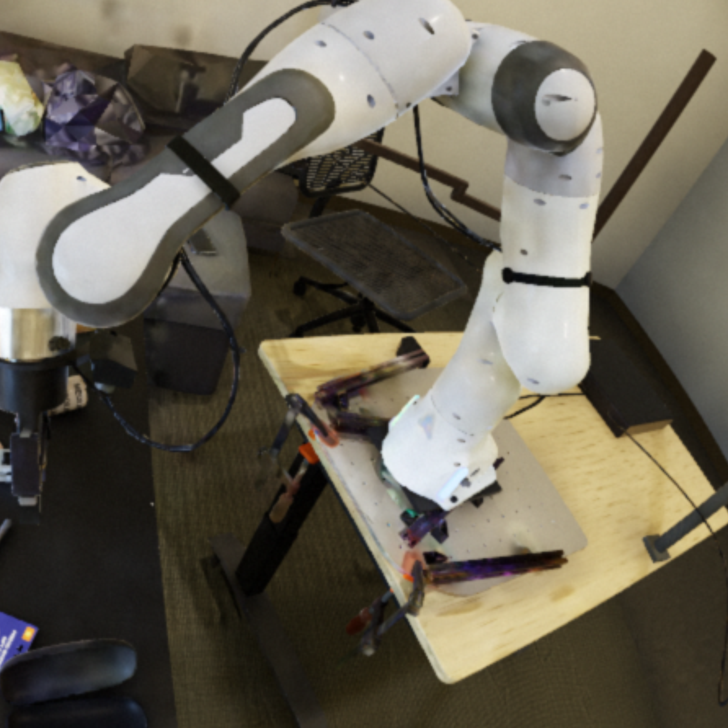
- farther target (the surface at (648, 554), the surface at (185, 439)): surface at (185, 439)
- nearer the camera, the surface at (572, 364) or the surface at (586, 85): surface at (586, 85)
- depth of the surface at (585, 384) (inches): 58.7
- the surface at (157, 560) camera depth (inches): 28.5
